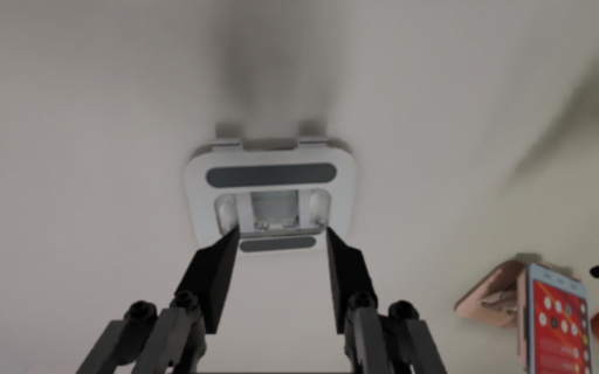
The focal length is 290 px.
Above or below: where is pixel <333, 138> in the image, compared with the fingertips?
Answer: above
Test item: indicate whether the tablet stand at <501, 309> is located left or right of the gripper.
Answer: right
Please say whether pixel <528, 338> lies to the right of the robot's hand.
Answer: yes
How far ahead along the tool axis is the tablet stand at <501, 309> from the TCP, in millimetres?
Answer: approx. 179 millimetres
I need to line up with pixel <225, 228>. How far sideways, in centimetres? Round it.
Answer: left by 7 centimetres
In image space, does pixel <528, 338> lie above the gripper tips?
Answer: no
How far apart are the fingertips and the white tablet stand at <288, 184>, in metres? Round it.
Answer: approx. 0.10 metres
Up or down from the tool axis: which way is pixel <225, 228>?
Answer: down
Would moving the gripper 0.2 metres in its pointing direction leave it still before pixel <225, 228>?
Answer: no
